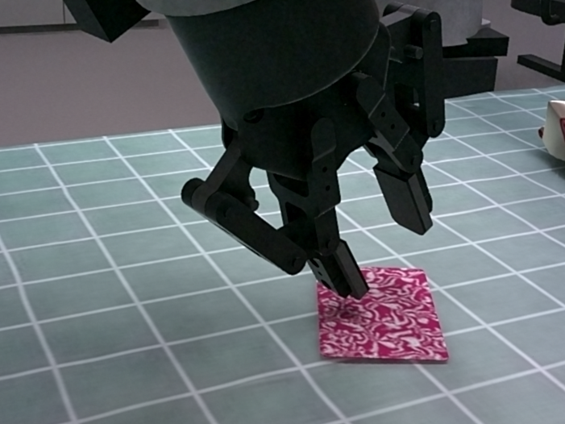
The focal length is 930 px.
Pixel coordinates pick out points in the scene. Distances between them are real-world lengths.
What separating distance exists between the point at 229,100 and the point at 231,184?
36mm

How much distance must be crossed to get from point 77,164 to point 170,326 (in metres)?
0.21

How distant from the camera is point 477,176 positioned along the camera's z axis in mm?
614

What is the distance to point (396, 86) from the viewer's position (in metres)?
0.42

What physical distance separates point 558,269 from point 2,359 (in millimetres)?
283

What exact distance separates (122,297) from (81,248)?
5.8 cm

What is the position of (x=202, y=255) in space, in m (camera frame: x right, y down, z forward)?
(-0.042, 0.023, 0.490)

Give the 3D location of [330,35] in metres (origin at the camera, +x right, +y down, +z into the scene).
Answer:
(0.017, -0.062, 0.325)

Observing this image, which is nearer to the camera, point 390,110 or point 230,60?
point 230,60

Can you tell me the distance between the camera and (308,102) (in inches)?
14.37

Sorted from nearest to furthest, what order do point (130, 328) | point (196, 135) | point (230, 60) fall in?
point (230, 60)
point (130, 328)
point (196, 135)

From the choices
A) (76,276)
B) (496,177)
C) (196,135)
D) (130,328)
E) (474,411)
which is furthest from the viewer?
(196,135)

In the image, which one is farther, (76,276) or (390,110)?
(76,276)

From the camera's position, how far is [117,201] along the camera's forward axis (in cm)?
55.0

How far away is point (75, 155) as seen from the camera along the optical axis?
619mm

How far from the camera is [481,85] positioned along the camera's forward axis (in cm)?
92.3

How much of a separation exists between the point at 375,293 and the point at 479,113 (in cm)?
33.0

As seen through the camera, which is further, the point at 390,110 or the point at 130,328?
the point at 130,328

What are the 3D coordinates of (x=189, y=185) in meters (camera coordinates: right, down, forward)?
(-0.036, -0.010, 0.367)

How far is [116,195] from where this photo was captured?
0.56 meters

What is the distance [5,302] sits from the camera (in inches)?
17.26

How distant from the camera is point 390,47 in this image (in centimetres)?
38.5

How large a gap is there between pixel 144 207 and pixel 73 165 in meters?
0.08
